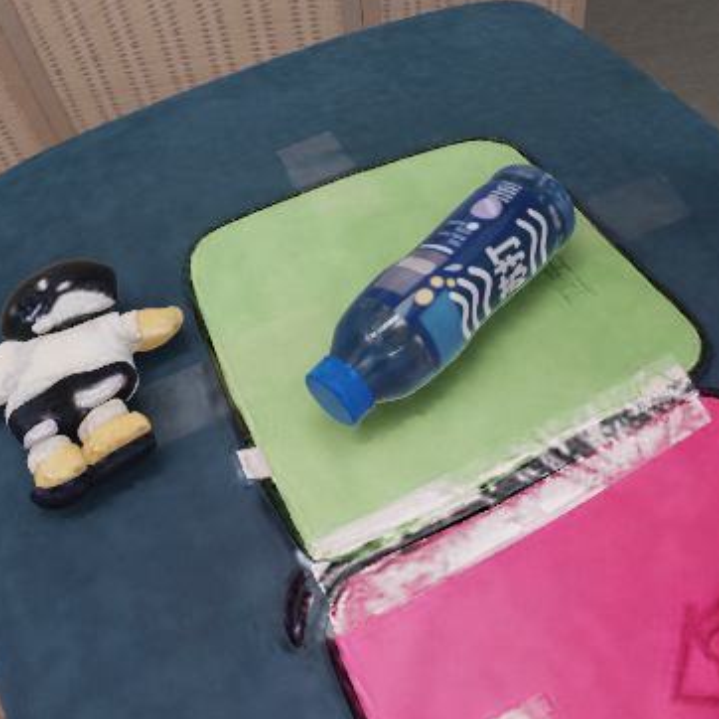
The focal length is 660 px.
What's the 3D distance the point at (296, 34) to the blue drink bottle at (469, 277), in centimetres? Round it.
Estimated: 76 centimeters.
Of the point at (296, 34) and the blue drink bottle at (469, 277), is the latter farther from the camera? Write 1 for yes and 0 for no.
0
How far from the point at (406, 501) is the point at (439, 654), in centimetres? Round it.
Looks like 9 centimeters.
